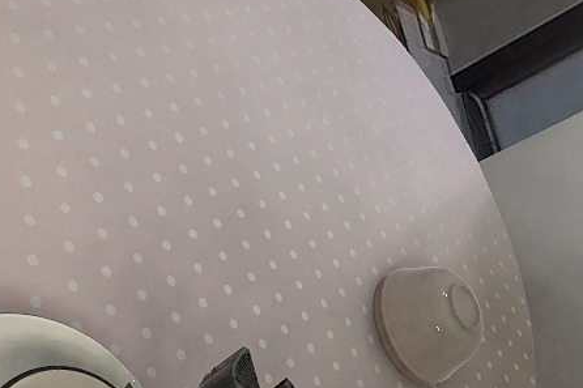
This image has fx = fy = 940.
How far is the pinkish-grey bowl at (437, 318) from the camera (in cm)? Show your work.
Real size ≈ 11.4 cm
Edges: (407, 269), (457, 369)
Apparent size = √((457 - 407)² + (369 - 269)²) = 112 px
Depth = focal length · real size / apparent size = 940 · 11.4 / 112 = 95.7 cm
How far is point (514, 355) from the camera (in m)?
1.143
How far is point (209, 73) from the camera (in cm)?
89.3
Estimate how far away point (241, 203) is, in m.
0.856
